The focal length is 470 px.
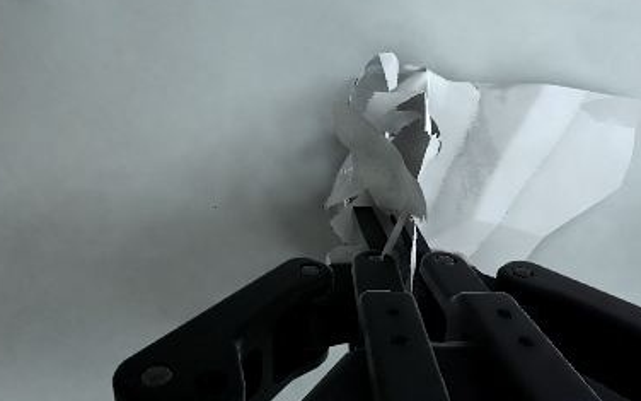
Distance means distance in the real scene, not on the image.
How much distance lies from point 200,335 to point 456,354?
0.167 feet

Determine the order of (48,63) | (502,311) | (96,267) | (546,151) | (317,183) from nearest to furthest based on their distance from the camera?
(502,311) → (546,151) → (317,183) → (48,63) → (96,267)

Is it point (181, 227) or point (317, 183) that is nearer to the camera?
point (317, 183)

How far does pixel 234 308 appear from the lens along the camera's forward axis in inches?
3.98

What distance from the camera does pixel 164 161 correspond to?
259 millimetres

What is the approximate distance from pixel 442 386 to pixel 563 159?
0.154m

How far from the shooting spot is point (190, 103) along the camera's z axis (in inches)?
9.56

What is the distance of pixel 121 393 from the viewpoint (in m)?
0.078

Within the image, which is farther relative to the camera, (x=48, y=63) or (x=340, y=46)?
(x=48, y=63)

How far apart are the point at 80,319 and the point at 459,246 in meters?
0.258

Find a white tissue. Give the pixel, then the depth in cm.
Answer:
[498, 132], 19.8 cm

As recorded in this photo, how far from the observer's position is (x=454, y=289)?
11.3 cm

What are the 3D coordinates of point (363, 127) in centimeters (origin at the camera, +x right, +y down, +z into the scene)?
(1.4, -2.4, 15.5)

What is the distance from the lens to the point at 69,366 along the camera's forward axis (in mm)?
339

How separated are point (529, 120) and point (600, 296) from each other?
9.8 centimetres

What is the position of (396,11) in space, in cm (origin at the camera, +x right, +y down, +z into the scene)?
(3.2, -8.0, 20.3)

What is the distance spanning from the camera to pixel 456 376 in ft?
0.289

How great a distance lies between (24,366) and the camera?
13.93 inches
